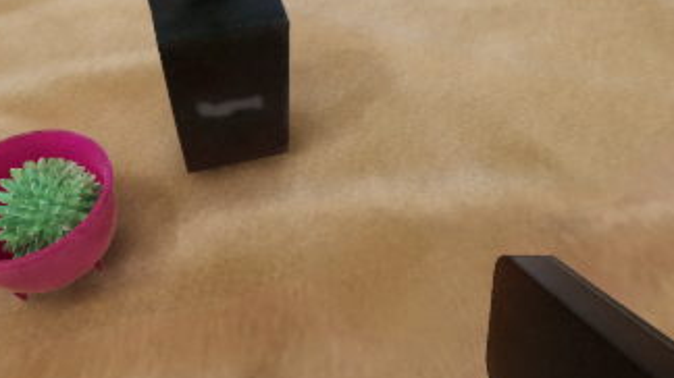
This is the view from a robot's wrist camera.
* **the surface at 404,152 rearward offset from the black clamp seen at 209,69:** 6 cm
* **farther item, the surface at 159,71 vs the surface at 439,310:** the surface at 159,71
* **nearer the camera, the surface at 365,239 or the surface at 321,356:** the surface at 321,356
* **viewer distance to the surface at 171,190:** 19 cm
